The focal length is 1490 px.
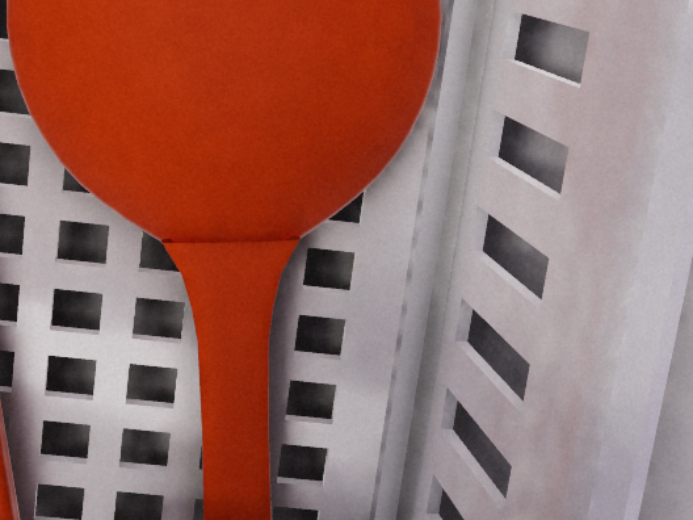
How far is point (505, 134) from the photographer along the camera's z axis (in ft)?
0.53

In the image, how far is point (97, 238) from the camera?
6.33 inches

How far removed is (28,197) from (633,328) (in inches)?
2.52

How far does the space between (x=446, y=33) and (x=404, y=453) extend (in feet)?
0.15

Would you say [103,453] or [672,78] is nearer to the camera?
[672,78]

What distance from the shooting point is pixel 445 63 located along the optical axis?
15.2 centimetres

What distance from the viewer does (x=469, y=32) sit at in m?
0.15

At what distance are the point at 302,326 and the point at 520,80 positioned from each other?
39 mm

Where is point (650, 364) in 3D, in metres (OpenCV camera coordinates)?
(0.025, 0.008, 0.122)

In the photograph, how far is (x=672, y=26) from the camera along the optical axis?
0.379ft

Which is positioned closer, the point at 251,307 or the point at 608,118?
the point at 608,118

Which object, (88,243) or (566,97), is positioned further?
(88,243)

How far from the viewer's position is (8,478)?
0.15 metres

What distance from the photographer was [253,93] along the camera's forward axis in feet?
0.46

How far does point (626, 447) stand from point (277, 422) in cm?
4.7

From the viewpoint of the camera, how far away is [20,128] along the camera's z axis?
14.9 centimetres

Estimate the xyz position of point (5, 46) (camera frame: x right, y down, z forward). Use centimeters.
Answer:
(-3.4, -2.1, 14.7)
